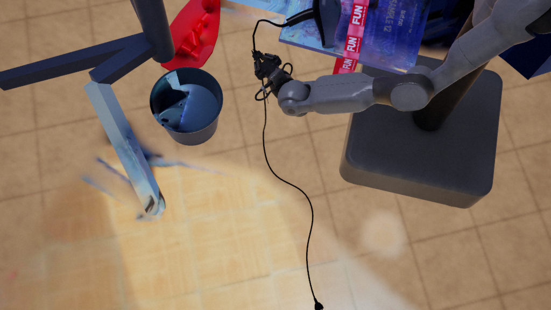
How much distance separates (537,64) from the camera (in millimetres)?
2643

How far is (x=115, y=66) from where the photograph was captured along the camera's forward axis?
2192 millimetres

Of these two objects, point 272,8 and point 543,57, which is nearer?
point 272,8

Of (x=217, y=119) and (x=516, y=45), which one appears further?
(x=516, y=45)

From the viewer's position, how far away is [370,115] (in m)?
2.38

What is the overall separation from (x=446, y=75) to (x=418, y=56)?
1.04 metres

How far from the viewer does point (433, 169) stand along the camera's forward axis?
2305 mm

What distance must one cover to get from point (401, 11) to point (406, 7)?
0.02 m

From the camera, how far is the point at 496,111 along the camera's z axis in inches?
94.68

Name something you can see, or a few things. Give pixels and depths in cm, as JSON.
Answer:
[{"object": "dark blue bucket", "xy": [188, 90], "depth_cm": 254.8}, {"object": "red ribbon strip", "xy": [351, 44], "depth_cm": 172.7}, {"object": "black cord", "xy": [319, 306], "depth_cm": 234.6}]

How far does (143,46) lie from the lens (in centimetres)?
223.7

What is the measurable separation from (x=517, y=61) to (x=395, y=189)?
90.6 centimetres

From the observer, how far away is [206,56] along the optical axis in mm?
2721

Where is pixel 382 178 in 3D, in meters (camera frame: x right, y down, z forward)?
(0.425, 0.093, 2.343)

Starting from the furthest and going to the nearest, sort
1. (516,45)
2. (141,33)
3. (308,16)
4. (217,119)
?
(516,45), (217,119), (141,33), (308,16)

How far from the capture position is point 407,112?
239.0 centimetres

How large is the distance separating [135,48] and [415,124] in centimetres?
113.8

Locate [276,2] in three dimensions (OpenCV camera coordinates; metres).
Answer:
(0.002, -0.464, 1.797)
